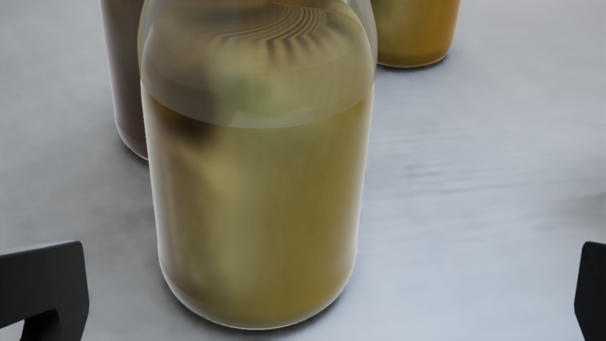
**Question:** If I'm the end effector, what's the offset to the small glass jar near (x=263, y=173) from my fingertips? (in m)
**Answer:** Left: 0.015m, then up: 0.004m, then forward: 0.044m

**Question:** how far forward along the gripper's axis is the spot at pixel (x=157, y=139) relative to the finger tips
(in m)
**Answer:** 0.055m

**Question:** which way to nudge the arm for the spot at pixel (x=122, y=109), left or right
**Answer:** Left

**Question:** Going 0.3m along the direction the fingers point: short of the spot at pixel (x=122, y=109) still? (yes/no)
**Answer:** No

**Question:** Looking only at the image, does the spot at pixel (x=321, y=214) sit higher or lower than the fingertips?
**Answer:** Higher

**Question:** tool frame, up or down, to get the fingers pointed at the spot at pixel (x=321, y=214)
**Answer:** Down

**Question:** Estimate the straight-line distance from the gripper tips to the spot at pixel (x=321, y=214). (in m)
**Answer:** 0.056m

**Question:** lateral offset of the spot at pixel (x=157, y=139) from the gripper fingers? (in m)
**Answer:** Left: 0.042m

